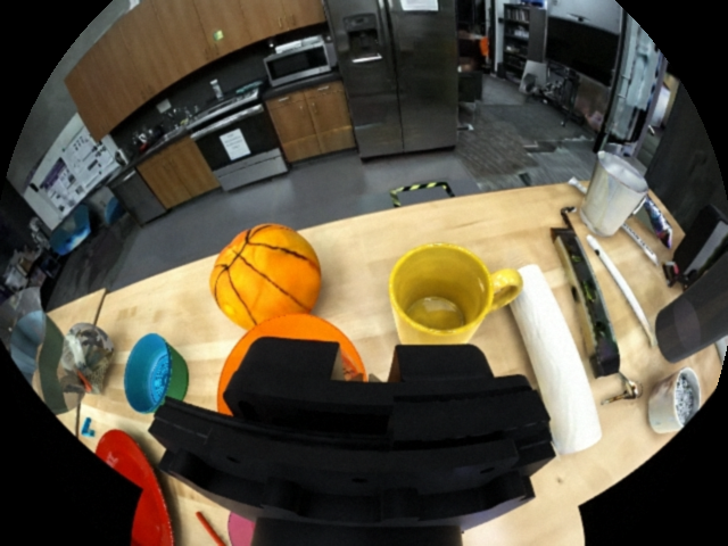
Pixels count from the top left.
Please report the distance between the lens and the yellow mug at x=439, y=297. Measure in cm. 29.0 cm
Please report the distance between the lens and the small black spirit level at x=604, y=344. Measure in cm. 19.9 cm
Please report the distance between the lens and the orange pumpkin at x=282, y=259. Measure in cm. 25.0 cm
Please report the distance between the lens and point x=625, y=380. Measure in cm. 17.5 cm
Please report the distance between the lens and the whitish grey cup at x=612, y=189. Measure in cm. 22.9 cm
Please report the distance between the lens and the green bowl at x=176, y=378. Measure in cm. 25.5 cm
